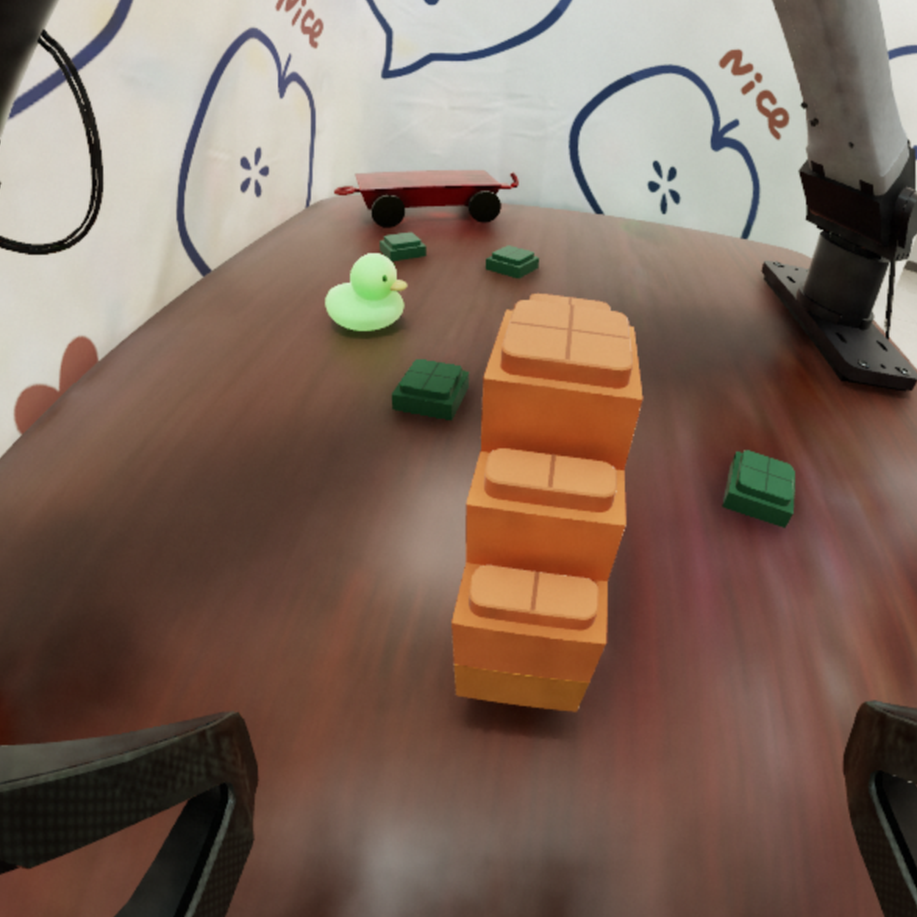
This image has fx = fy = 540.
How far do I shift left or right to line up with the green toy duck at (366,283)? (Unit: centimeters) Answer in JSON. Count right as positive. -> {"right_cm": -9.7}
The spot at pixel (864,914), relative to the gripper: left side or right side? Answer in JSON. -> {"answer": "right"}
What forward advance puts the fingertips level with the green toy duck at (366,283)? (Unit: centimeters) Answer in JSON. -> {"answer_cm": 24.2}
Question for the scene: gripper goes 1.5 cm ahead in its facing direction — is the spot at pixel (505,636) still beyond it? Answer in JSON. -> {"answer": true}
